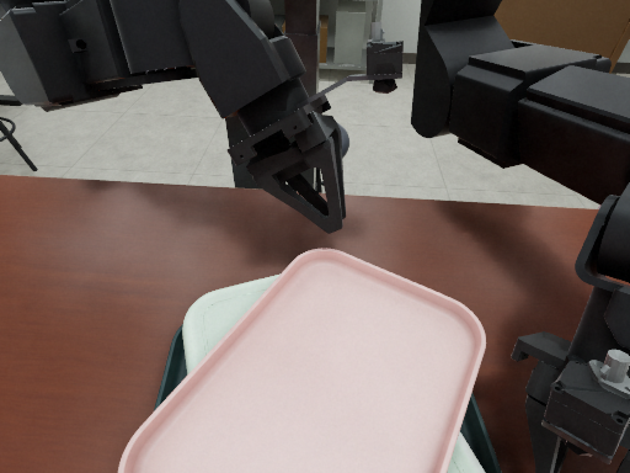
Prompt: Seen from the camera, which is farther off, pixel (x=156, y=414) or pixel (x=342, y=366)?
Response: Pixel (x=342, y=366) is farther.

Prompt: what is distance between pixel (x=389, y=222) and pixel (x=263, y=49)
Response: 25.9 cm or so.

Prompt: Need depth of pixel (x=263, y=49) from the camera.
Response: Approximately 25.2 cm.

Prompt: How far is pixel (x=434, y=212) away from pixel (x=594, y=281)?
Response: The distance is about 26.3 cm.

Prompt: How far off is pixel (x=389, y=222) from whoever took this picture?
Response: About 45.4 cm from the camera.

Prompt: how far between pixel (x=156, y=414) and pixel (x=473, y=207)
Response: About 41.0 cm apart.

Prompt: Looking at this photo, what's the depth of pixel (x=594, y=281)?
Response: Approximately 21.3 cm.

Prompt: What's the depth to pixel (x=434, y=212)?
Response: That's 47.0 cm.

